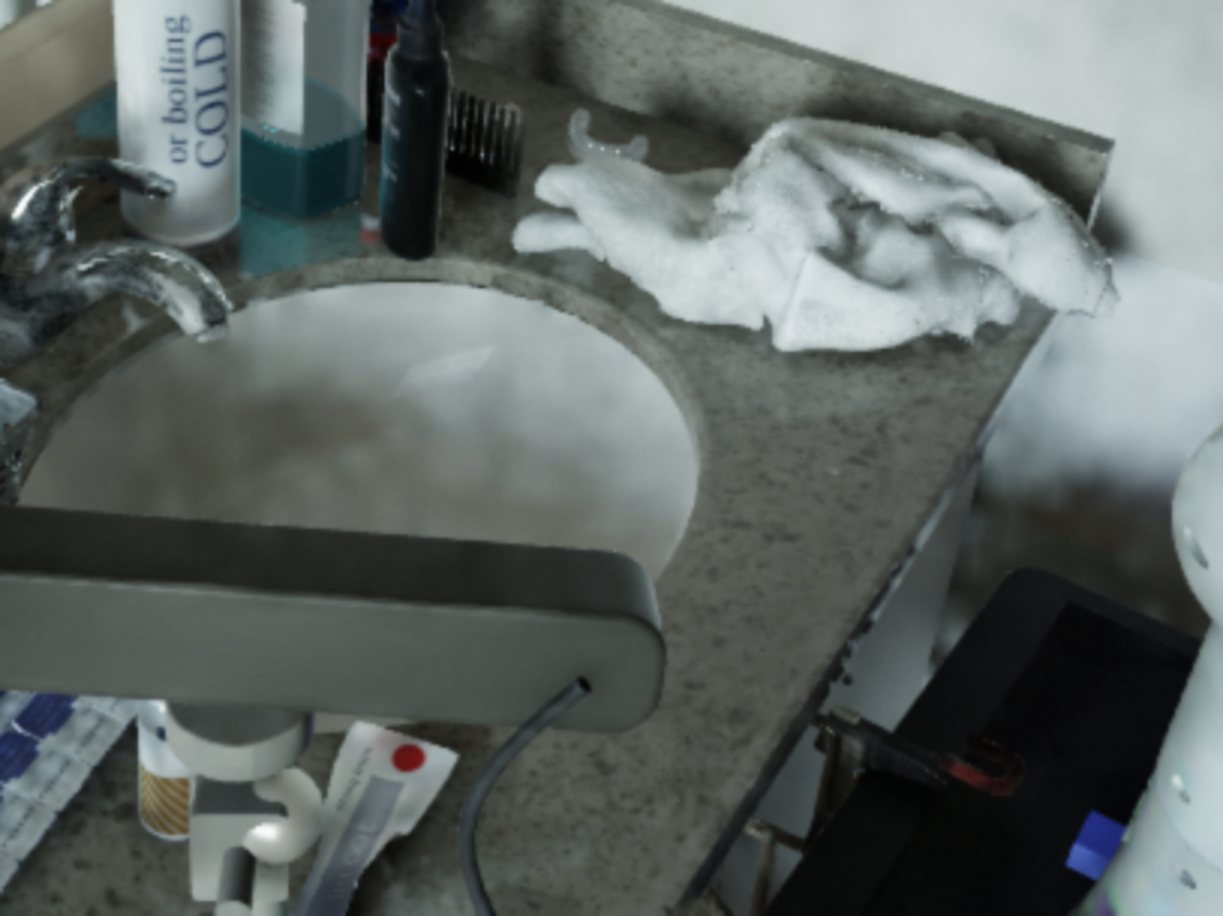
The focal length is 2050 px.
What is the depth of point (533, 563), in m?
0.45
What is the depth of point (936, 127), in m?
1.33
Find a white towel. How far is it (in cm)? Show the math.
Location: (851, 286)
Opposite edges: (510, 232), (1090, 232)
Size in pixels = 1090 - 510 = 580 px
True size ≈ 34.9 cm
Distance from the camera = focal length * true size / size in pixels = 2050 * 34.9 / 580 = 123.4 cm
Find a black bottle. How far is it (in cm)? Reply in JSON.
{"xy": [407, 109], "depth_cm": 121.0}
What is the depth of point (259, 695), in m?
0.44
